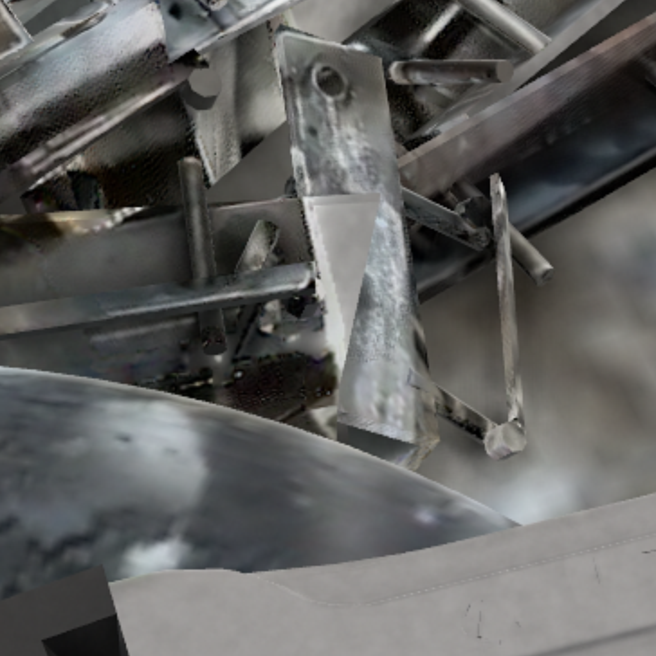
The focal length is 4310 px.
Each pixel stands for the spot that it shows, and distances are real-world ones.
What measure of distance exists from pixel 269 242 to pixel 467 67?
12.0 centimetres

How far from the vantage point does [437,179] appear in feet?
4.600

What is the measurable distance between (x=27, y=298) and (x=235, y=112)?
0.391 ft

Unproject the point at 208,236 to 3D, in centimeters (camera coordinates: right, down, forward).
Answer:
(-3.7, -2.8, 132.4)

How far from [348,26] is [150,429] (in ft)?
1.225

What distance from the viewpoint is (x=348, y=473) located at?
1.094m

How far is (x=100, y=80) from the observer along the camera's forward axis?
4.502 feet

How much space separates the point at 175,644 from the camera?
0.851m

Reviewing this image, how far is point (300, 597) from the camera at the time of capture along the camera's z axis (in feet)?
2.813

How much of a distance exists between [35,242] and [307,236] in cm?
8.6

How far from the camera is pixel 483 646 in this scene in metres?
0.851

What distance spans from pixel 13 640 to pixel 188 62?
0.549 m

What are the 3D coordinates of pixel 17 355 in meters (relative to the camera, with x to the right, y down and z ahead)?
(-0.096, 0.009, 1.332)

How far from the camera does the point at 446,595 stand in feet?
2.813

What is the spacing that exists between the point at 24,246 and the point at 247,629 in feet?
1.652

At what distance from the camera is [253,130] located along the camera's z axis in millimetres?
1427

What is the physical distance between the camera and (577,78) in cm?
141.4

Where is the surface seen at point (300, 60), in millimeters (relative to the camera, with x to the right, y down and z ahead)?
(-9, -84, 1355)
